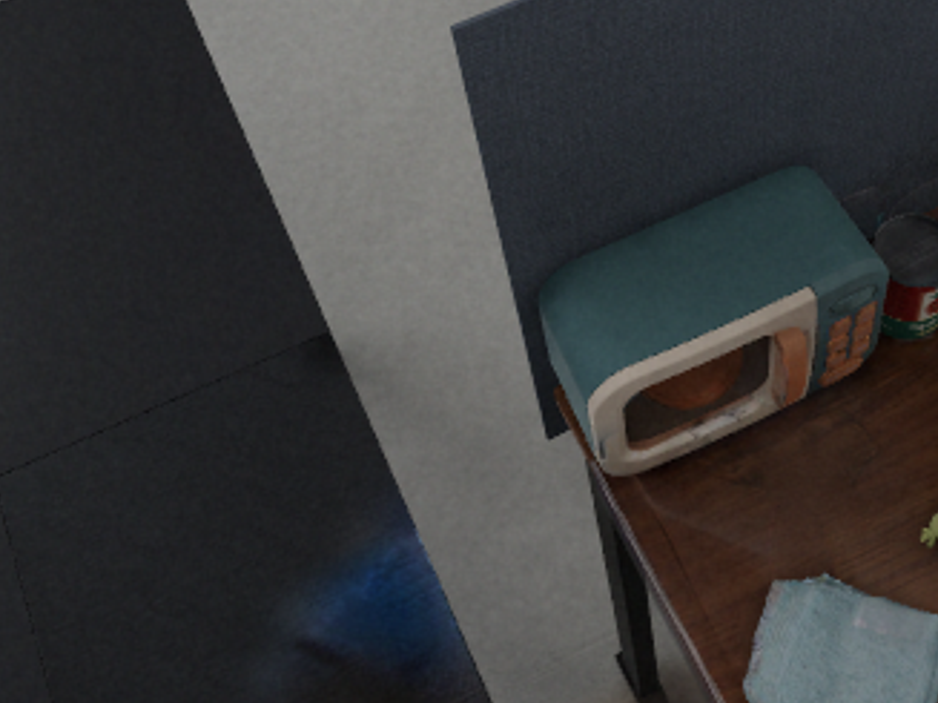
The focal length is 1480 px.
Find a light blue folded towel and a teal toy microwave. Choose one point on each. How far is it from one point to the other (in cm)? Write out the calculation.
Light blue folded towel: pixel (882, 667), depth ≈ 100.7 cm
Teal toy microwave: pixel (692, 319), depth ≈ 101.0 cm
Difference in the image plane ≈ 26.8 cm
Depth difference = 101.0 - 100.7 = 0.3 cm
Straight-line distance = √(difference in the image plane² + depth difference²) = √(26.8² + 0.3²) = 26.8 cm
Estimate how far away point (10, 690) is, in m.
0.989
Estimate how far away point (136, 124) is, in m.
1.258
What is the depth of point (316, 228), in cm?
207.5
